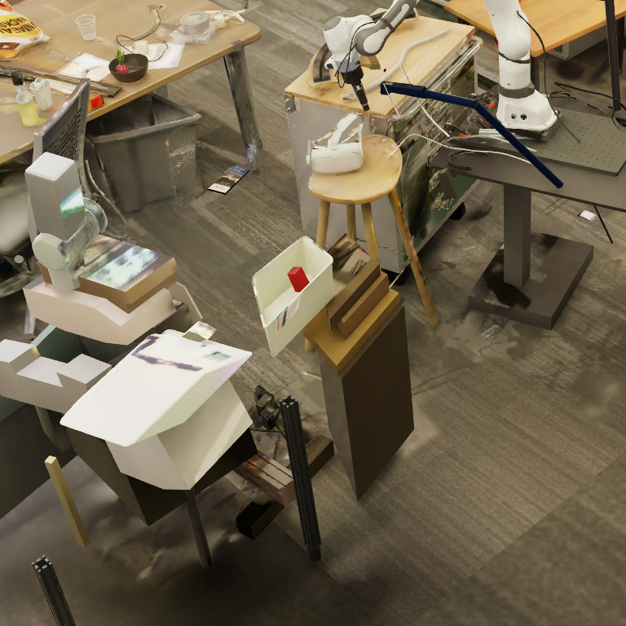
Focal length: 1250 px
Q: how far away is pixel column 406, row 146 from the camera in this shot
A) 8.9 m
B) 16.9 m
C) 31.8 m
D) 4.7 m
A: D) 4.7 m
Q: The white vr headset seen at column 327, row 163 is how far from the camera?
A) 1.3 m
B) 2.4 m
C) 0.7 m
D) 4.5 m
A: D) 4.5 m
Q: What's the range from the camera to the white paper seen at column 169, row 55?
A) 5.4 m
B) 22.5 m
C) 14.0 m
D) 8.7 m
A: A) 5.4 m
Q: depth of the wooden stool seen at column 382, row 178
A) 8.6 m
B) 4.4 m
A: B) 4.4 m
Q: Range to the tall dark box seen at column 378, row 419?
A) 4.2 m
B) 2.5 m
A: A) 4.2 m
